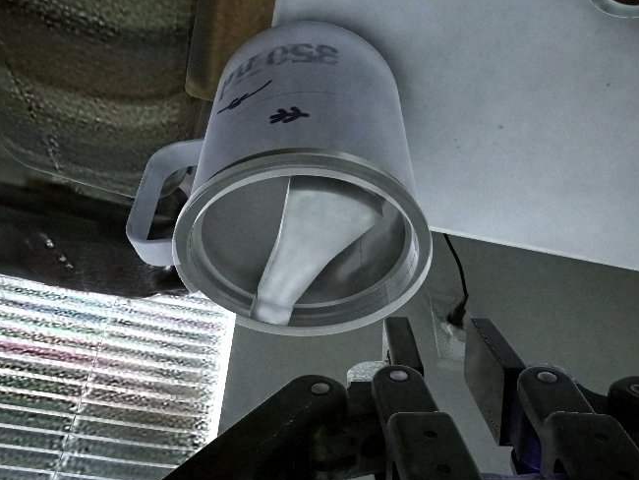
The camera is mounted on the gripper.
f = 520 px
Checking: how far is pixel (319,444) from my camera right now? 11.2 centimetres.
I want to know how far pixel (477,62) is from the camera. 24.3 centimetres.
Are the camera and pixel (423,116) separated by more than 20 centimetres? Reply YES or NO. YES.
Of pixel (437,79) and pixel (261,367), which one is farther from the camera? Pixel (261,367).
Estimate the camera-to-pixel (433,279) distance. 84.3 centimetres.
